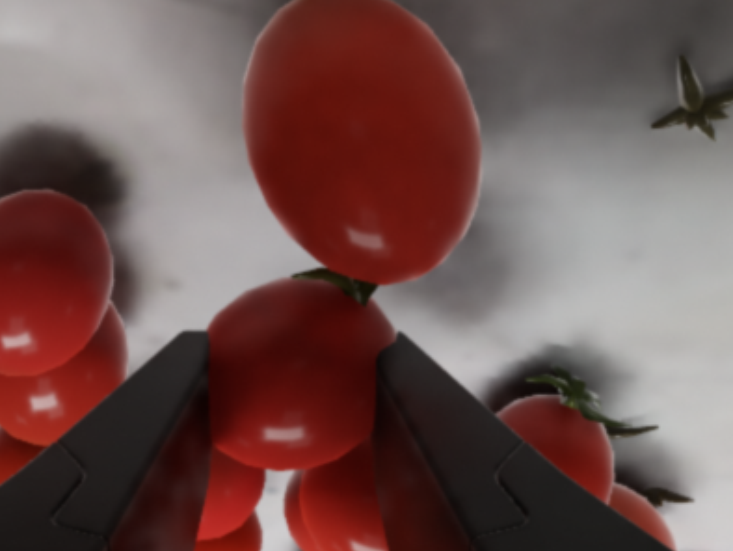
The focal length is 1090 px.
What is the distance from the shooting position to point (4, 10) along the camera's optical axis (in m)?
0.138

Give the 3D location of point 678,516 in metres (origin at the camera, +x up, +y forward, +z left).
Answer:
(-0.050, 0.231, -0.064)

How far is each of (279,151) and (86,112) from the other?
0.047 meters

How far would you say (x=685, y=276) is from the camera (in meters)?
0.175

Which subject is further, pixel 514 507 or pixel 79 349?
pixel 79 349

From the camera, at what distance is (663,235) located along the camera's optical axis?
16.8cm

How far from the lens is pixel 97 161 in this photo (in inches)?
6.19

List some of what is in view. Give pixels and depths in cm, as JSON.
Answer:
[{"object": "cherry tomato", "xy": [300, 386], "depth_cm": 13.0}]

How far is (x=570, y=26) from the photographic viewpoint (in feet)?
0.459

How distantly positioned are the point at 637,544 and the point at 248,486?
10.8 centimetres

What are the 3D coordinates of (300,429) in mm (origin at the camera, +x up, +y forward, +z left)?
(-19, 132, 8)

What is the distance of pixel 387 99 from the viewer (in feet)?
0.371

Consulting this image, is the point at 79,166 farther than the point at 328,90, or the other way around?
the point at 79,166

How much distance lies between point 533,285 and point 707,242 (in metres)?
0.027

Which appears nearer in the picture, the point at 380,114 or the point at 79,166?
the point at 380,114

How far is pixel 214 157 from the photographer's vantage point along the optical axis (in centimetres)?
15.7

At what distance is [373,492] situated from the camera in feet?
0.486

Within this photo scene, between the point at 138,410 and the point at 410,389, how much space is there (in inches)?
1.18
